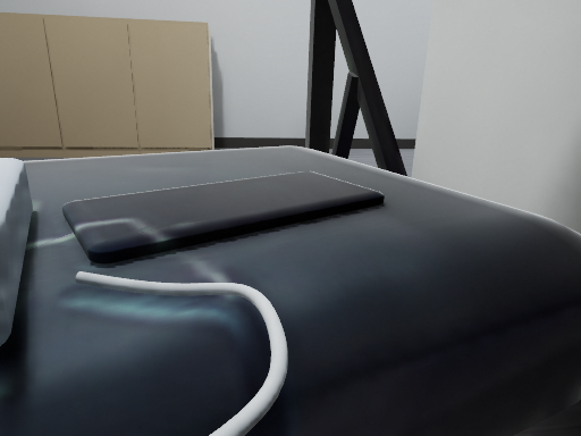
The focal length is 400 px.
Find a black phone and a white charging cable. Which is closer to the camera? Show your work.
Black phone: at (270, 198), depth ≈ 23.0 cm
White charging cable: at (270, 385), depth ≈ 9.0 cm
Compare the depths: 9.0 < 23.0
Answer: white charging cable
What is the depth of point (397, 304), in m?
0.158
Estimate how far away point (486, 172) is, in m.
1.532
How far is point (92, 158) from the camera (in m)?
0.373
